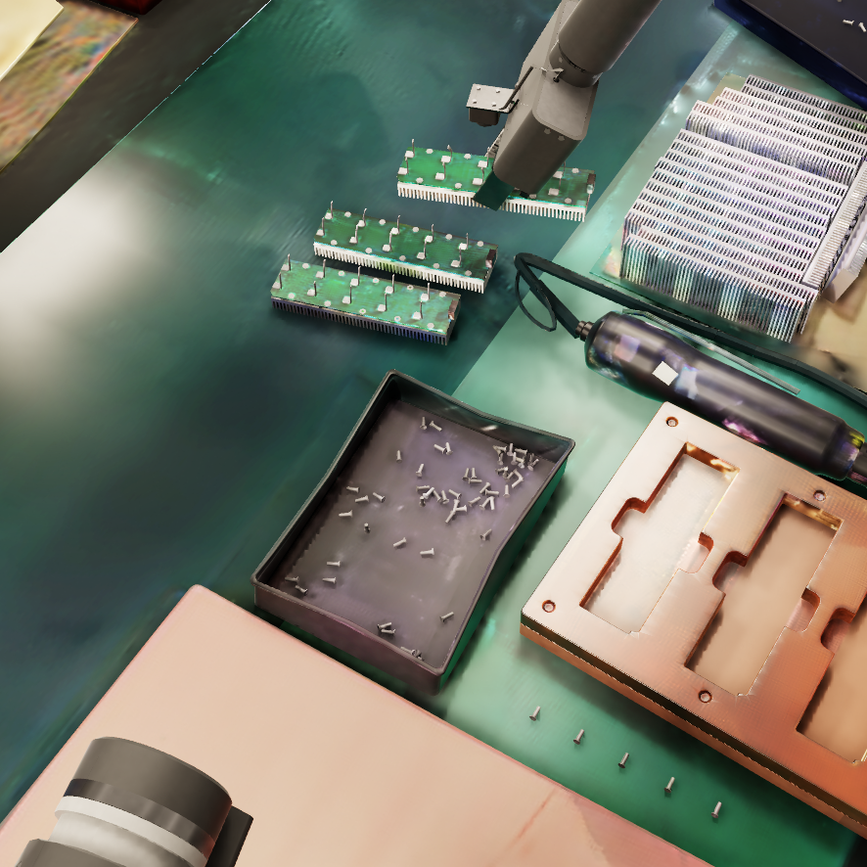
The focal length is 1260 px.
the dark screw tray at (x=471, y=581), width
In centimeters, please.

The span of the dark screw tray at (x=471, y=581) from edge to edge is 16.1 cm.

